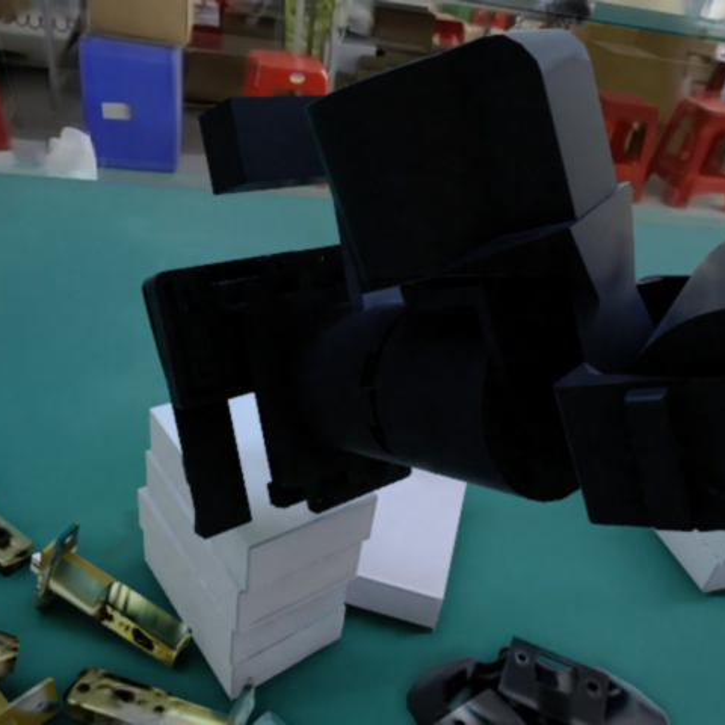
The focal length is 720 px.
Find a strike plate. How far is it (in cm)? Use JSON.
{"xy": [524, 700], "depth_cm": 38.4}
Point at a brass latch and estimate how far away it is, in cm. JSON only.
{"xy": [166, 629], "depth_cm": 38.3}
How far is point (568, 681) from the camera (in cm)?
40.6
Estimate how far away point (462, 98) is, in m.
0.164
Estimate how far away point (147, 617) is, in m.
0.384
